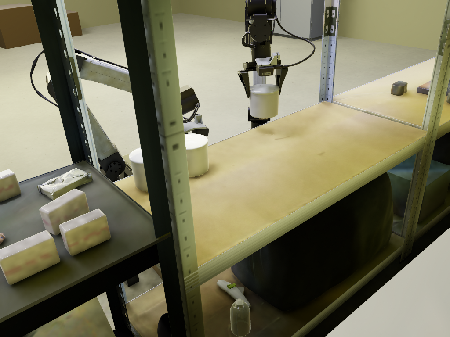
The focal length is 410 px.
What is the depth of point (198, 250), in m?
0.781
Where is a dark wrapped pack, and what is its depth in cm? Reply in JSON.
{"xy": [399, 87], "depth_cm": 145.0}
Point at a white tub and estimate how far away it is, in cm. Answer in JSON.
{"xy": [260, 110], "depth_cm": 120.1}
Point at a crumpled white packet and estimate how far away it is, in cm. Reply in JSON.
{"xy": [79, 177], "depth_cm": 80.2}
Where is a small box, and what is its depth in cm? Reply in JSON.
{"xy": [20, 252], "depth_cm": 56.1}
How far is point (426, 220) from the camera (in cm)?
147.9
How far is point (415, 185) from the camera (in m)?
1.300
